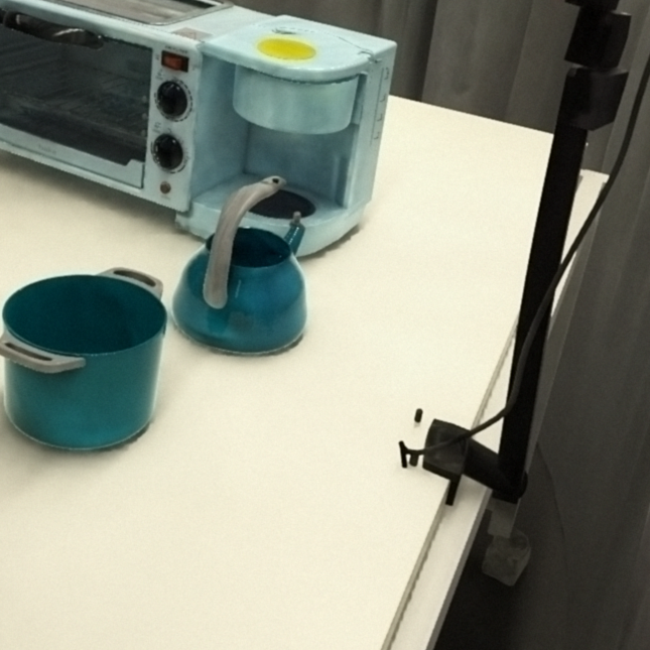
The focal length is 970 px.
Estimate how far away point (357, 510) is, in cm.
65.4
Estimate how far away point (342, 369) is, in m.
0.812
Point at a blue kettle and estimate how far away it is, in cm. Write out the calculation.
Pixel: (244, 307)
Edges: (236, 190), (240, 352)
Apparent size = sqrt((240 - 236)^2 + (352 - 190)^2) = 162 px
Actual size: about 13.5 cm
Depth = focal length * actual size / apparent size = 970 * 13.5 / 162 = 80.8 cm
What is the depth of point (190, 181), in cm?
97.3
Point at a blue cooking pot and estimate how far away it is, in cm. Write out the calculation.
Pixel: (106, 372)
Edges: (4, 372), (163, 349)
Apparent size = sqrt((163 - 4)^2 + (372 - 349)^2) = 161 px
Actual size: about 10.9 cm
Depth = focal length * actual size / apparent size = 970 * 10.9 / 161 = 65.7 cm
